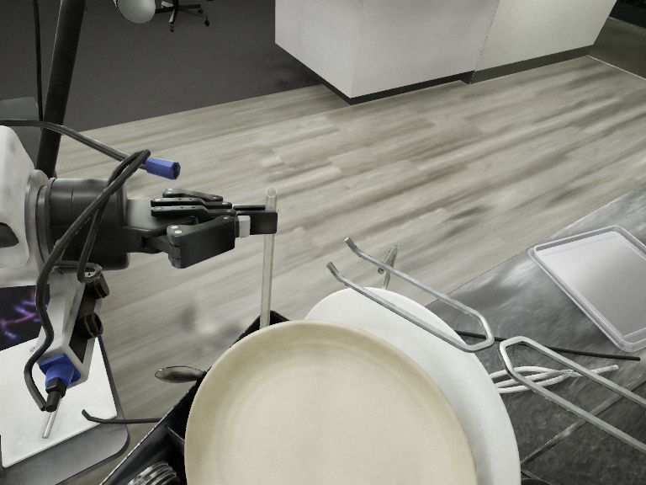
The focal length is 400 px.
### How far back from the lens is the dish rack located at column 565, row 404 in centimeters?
20.8 cm

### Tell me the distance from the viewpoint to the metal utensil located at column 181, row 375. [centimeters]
37.1 cm

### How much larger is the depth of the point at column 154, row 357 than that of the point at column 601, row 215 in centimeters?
59.4 cm

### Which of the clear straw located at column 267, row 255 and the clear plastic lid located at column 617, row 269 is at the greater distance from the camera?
the clear plastic lid

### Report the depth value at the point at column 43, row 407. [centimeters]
25.2 cm

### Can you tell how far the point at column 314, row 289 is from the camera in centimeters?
178.5 cm

